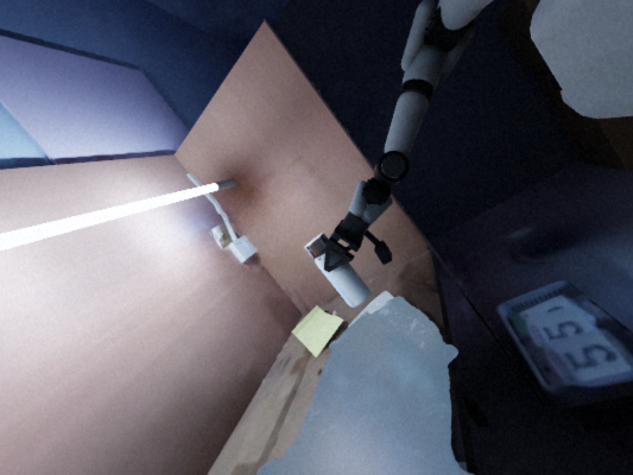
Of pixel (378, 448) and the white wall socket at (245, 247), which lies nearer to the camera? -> pixel (378, 448)
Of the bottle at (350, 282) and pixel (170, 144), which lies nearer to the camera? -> bottle at (350, 282)
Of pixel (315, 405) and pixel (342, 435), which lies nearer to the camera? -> pixel (342, 435)
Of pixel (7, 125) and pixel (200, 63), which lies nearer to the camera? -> pixel (7, 125)
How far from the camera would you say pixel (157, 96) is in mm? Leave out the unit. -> 1177
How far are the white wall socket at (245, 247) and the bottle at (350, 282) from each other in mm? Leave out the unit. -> 565
